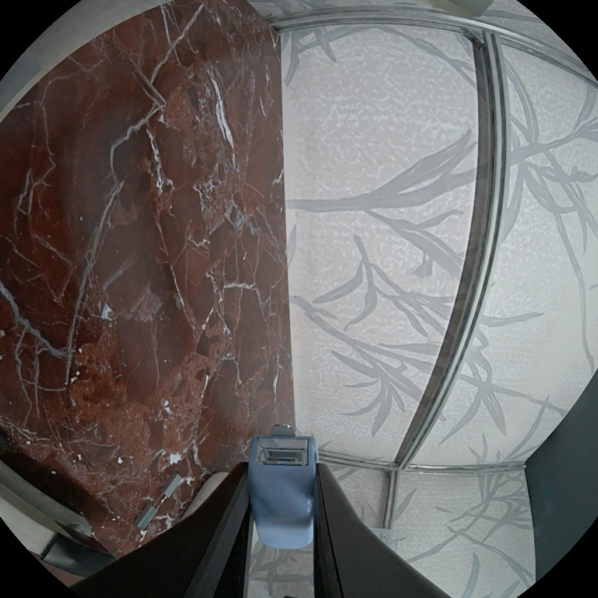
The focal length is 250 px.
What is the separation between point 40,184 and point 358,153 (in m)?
0.45

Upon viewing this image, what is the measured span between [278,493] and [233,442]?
33.0cm

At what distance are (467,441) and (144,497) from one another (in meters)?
0.86

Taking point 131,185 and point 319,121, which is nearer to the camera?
point 131,185

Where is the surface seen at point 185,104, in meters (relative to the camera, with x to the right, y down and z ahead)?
(-0.101, -0.174, 0.166)

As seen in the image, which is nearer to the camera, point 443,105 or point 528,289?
point 443,105

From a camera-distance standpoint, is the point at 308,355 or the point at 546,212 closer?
the point at 546,212

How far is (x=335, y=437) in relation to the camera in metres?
0.75

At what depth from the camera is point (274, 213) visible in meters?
0.39

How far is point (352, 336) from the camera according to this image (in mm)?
567

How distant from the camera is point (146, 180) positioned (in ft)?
0.51

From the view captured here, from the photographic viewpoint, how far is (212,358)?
27.5cm

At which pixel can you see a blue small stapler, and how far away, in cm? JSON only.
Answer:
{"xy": [294, 463], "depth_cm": 7.1}

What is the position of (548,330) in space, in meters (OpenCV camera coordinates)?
(0.589, 0.074, 0.392)

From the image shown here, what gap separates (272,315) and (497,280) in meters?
0.45

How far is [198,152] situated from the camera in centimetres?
20.1

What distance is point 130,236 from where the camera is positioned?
0.15 m

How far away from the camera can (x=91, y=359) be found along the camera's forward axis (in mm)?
128
